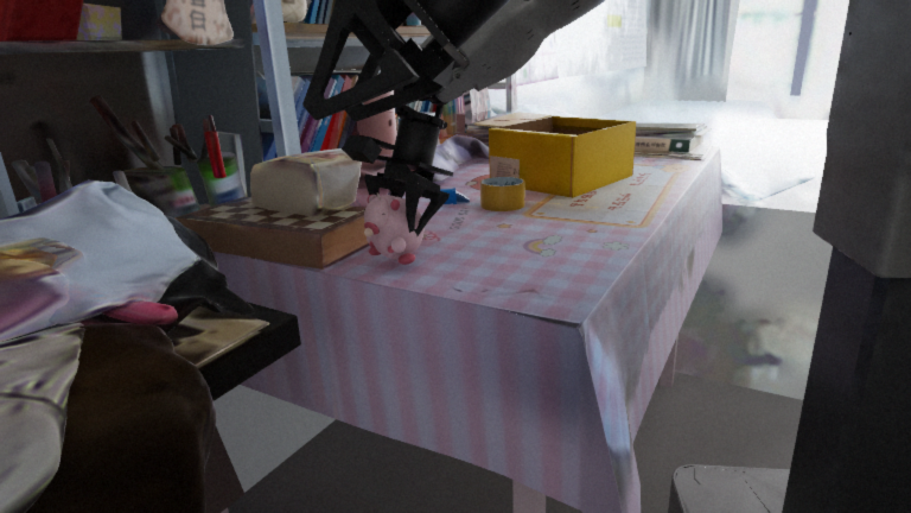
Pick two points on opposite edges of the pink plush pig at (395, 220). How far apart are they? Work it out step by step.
Physical size ≈ 8.3 cm
Edge pixels: (386, 257), (401, 198)
Size in the image = √((401 - 386)² + (257 - 198)²) = 61 px
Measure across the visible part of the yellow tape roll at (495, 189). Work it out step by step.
Physical size ≈ 8.1 cm
Edge pixels: (480, 194), (525, 194)
Size in the image = 525 - 480 = 45 px
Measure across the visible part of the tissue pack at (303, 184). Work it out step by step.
Physical size ≈ 18.2 cm
Edge pixels: (250, 190), (359, 178)
Size in the image = √((359 - 250)² + (190 - 178)²) = 110 px
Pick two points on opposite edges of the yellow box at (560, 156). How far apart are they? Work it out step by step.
Physical size ≈ 31.6 cm
Edge pixels: (488, 152), (633, 161)
Size in the image = √((633 - 488)² + (161 - 152)²) = 145 px
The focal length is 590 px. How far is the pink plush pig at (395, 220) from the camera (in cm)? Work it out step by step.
Depth = focal length · physical size / size in the image = 590 · 8.3 / 61 = 80.3 cm
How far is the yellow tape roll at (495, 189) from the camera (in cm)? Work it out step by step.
Depth = focal length · physical size / size in the image = 590 · 8.1 / 45 = 106.2 cm
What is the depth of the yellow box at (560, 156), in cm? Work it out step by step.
Depth = focal length · physical size / size in the image = 590 · 31.6 / 145 = 128.6 cm
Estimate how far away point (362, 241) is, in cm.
88.6
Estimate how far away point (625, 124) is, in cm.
122.7
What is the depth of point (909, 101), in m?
0.583
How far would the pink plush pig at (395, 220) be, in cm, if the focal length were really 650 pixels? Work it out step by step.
Depth = focal length · physical size / size in the image = 650 · 8.3 / 61 = 88.4 cm
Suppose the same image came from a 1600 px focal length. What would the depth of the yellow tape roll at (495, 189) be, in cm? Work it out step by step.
Depth = focal length · physical size / size in the image = 1600 · 8.1 / 45 = 288.0 cm
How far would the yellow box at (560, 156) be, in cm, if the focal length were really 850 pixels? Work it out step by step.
Depth = focal length · physical size / size in the image = 850 · 31.6 / 145 = 185.2 cm
